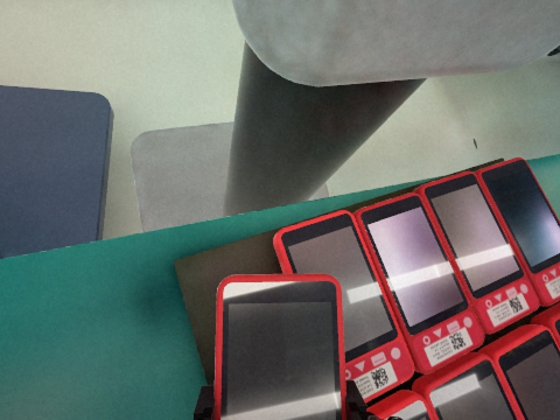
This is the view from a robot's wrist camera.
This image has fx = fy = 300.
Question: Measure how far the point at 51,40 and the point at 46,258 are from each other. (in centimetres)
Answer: 120.1

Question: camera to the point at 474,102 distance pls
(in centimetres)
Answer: 138.4

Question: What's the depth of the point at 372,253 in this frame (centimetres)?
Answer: 21.7

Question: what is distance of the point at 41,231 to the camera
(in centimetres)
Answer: 72.7

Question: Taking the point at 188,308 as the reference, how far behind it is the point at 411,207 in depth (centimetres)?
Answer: 3.4

